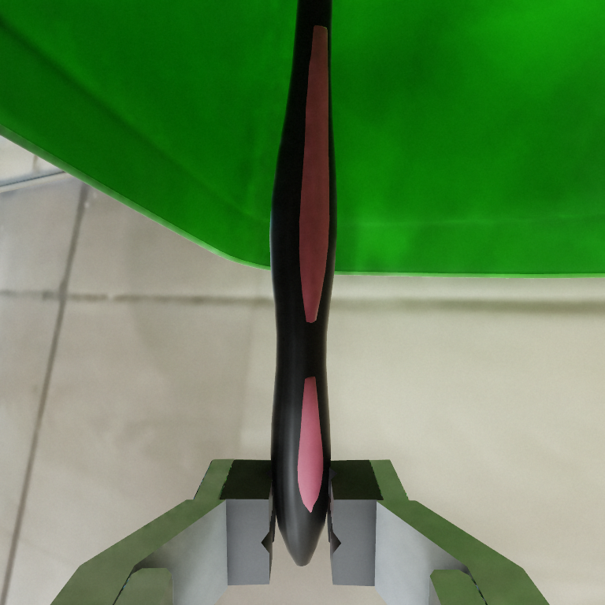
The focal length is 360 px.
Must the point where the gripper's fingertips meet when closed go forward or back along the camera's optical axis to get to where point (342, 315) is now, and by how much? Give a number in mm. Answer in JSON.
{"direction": "forward", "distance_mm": 52}

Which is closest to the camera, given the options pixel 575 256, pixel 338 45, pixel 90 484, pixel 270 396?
pixel 575 256

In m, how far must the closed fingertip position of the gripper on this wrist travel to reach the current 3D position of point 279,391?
0.031

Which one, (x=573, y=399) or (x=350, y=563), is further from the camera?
(x=573, y=399)

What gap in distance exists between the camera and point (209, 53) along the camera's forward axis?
0.299ft

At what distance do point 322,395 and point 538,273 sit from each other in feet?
0.202

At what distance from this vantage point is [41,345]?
0.213 meters

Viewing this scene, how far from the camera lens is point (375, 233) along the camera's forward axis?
10.4 centimetres

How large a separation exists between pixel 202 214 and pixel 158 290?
10.1cm

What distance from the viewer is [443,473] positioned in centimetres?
11.5

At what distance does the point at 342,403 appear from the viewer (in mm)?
133

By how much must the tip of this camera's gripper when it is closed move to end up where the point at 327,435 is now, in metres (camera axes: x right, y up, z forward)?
(0.006, 0.016, -0.011)

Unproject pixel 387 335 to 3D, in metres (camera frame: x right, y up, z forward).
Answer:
(0.031, -0.012, 0.130)

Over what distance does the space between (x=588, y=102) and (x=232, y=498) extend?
123 millimetres

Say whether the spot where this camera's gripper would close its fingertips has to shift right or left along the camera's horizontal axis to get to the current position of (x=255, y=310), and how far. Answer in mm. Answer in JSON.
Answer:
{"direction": "left", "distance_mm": 20}

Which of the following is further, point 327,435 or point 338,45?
point 338,45

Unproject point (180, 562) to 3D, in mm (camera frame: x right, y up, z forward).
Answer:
(-20, -43, 58)

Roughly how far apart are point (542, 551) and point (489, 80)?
134 mm

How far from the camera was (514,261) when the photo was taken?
90 mm

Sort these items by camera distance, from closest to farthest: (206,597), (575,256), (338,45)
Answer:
(206,597) < (575,256) < (338,45)

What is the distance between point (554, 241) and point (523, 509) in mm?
78

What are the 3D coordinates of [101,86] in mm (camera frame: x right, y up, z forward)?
(-37, 40, 65)

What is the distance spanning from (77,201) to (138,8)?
187mm

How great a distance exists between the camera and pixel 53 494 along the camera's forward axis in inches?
7.32

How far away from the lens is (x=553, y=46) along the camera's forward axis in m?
0.094

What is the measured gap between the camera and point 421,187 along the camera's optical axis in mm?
101
